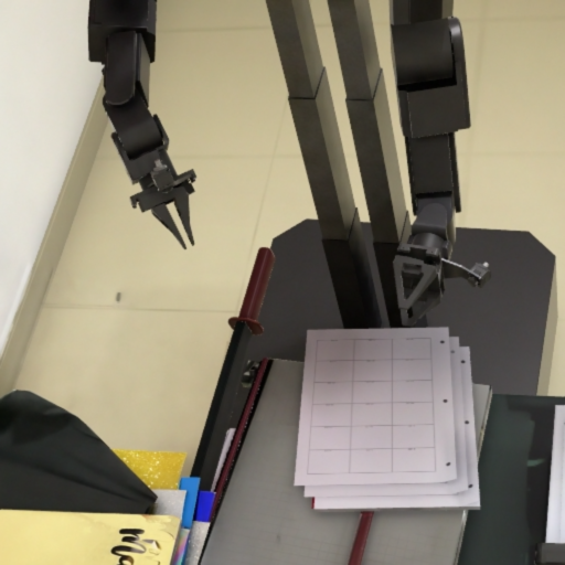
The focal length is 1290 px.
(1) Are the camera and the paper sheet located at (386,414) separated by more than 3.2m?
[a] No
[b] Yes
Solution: a
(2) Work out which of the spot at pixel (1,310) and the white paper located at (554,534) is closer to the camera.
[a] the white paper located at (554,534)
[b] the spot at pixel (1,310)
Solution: a
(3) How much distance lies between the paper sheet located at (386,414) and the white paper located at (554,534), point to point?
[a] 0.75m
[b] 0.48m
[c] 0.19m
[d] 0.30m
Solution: d
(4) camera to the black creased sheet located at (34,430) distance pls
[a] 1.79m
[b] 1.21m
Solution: a
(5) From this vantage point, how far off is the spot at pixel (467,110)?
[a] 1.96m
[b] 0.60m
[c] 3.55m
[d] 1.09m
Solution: a
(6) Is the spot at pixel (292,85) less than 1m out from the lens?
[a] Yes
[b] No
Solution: b
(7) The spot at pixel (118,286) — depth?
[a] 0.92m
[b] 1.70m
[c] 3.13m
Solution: c
